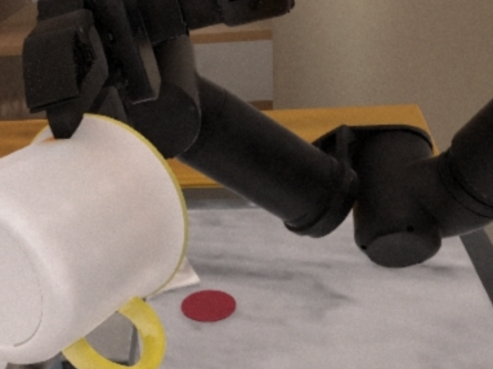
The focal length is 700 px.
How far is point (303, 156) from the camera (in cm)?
62.0
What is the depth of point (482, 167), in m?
0.572
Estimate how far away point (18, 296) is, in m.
0.288
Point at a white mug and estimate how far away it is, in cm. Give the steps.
Location: (98, 189)
Edge pixels: (26, 363), (76, 129)
Size in the image = sqrt((76 - 26)^2 + (363 - 129)^2) = 239 px
Real size: about 11.0 cm
Distance = focal length * real size / size in the image = 700 * 11.0 / 239 = 32.2 cm
